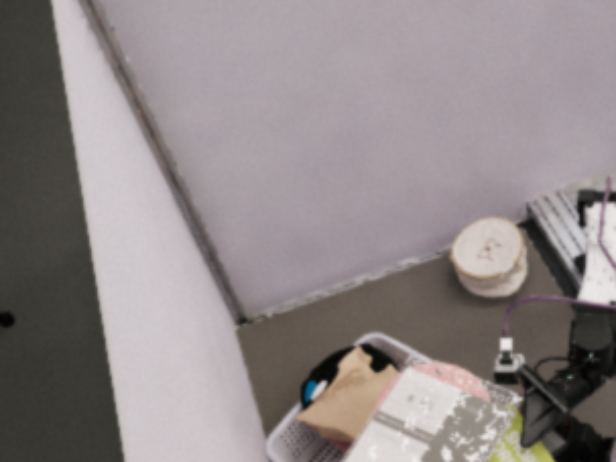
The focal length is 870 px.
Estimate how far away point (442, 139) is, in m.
1.850
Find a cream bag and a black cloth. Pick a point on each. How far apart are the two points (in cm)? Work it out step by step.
Cream bag: at (497, 267), depth ≈ 185.1 cm
Black cloth: at (326, 375), depth ≈ 172.2 cm
Difference across the image ≈ 42.0 cm
Depth difference = 185.1 - 172.2 = 12.9 cm
Distance = √(difference across the image² + depth difference²) = √(42.0² + 12.9²) = 43.9 cm
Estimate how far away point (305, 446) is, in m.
1.742
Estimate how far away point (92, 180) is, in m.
0.972
